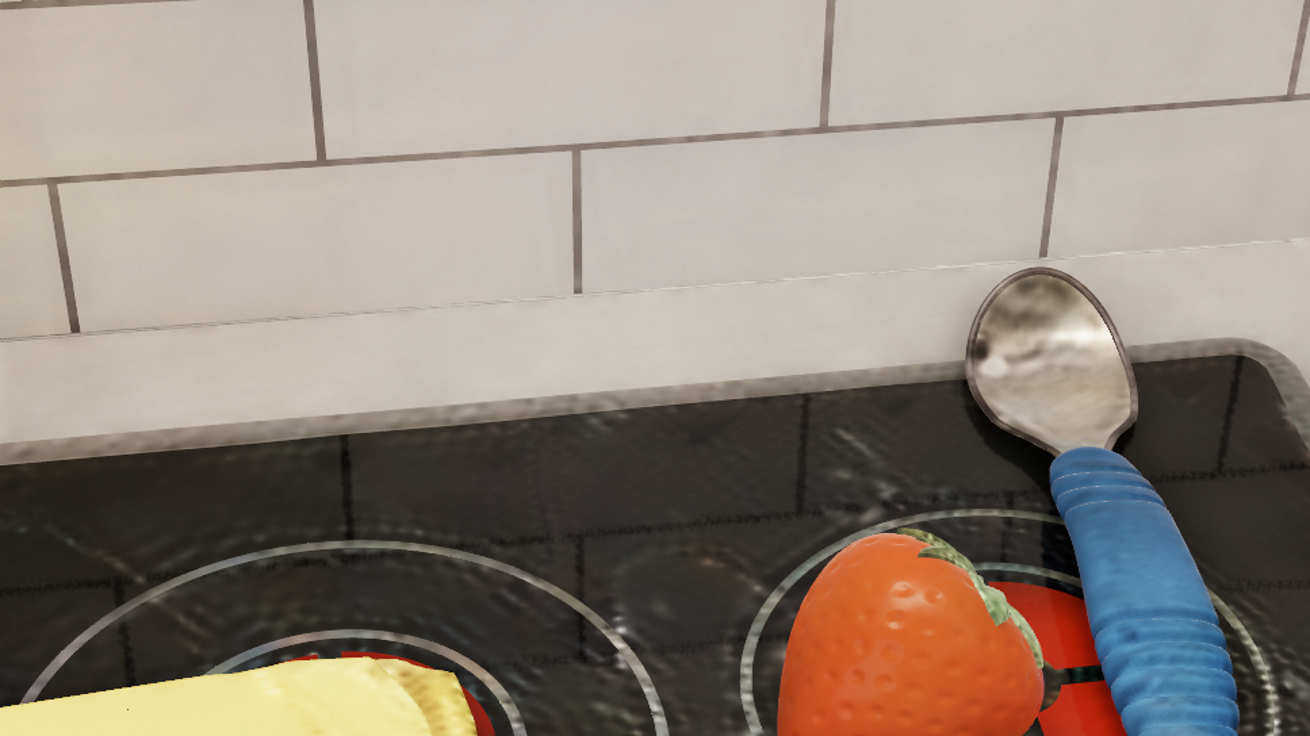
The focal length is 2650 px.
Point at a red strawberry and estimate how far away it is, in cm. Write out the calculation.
Position in the image: (958, 693)
Edges: (784, 661), (1043, 661)
Apparent size = 1043 - 784 = 259 px
Physical size ≈ 4.1 cm
Depth = focal length * physical size / apparent size = 2650 * 4.1 / 259 = 41.9 cm
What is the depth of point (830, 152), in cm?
52.9
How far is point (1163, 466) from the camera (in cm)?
50.0
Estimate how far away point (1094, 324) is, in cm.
52.4
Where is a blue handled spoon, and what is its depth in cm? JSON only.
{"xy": [1048, 372], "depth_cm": 51.8}
